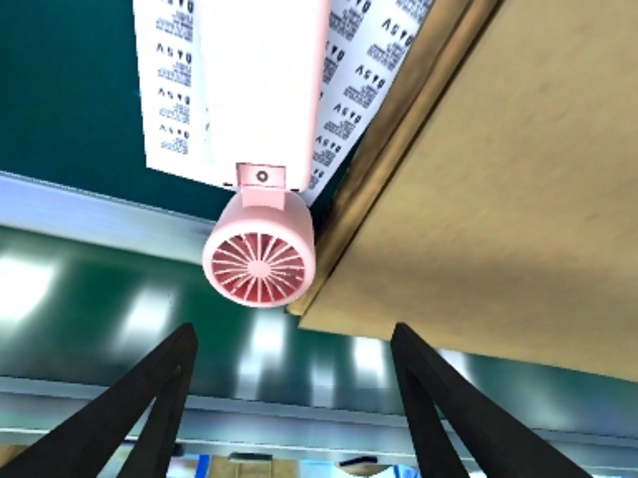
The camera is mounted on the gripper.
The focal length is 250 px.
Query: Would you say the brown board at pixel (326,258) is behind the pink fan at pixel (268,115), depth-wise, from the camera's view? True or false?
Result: True
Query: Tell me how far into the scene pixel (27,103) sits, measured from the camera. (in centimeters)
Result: The scene depth at pixel (27,103) is 11.9 centimetres.
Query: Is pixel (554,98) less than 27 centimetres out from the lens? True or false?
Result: True
